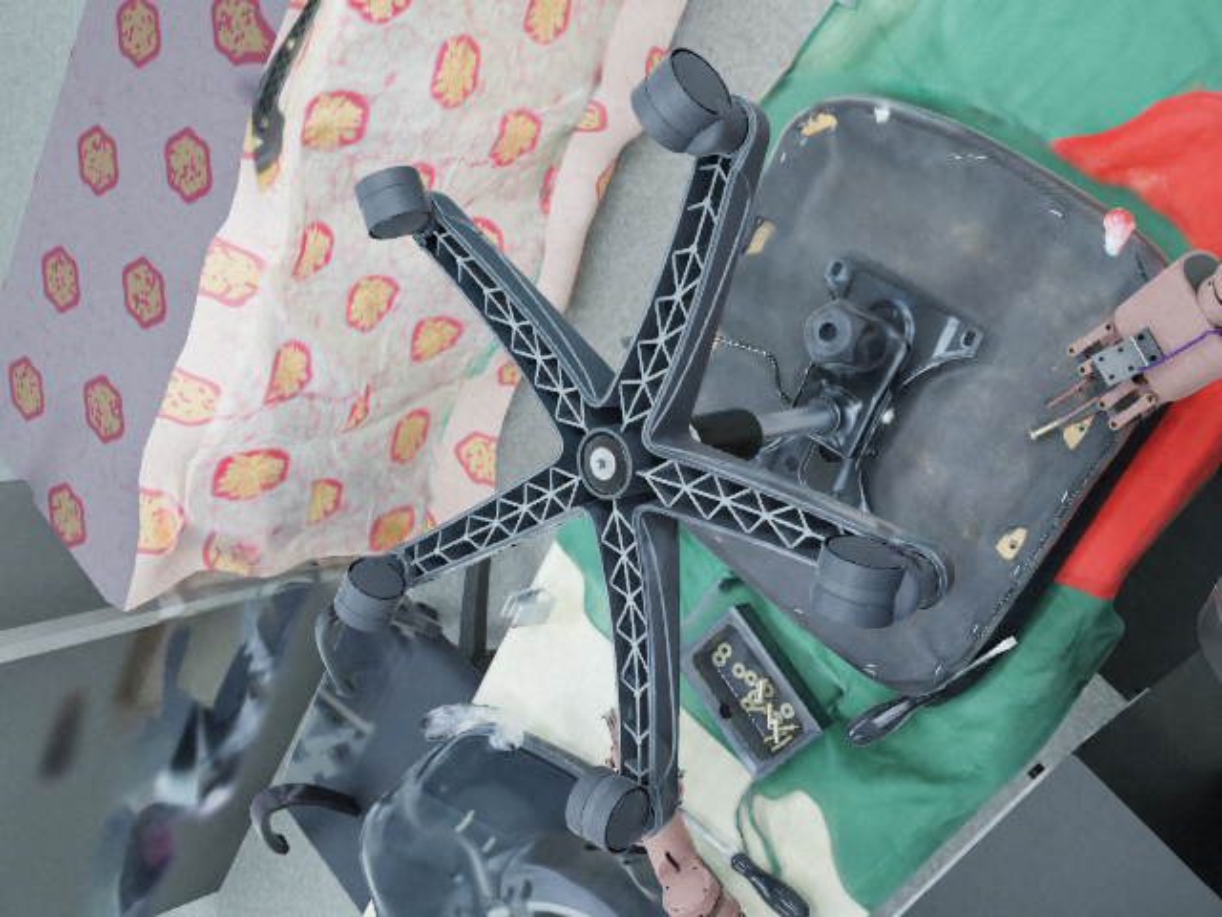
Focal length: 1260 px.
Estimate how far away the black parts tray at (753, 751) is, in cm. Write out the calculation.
Actual span ~ 17.0 cm
Edge pixels: (706, 626), (795, 753)
Span in the image = sqrt((795 - 706)**2 + (753 - 626)**2) = 155 px
Depth = focal length * actual span / span in the image = 1260 * 17.0 / 155 = 138.2 cm
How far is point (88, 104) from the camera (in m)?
1.952
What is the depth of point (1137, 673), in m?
1.646
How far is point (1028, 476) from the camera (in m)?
1.174
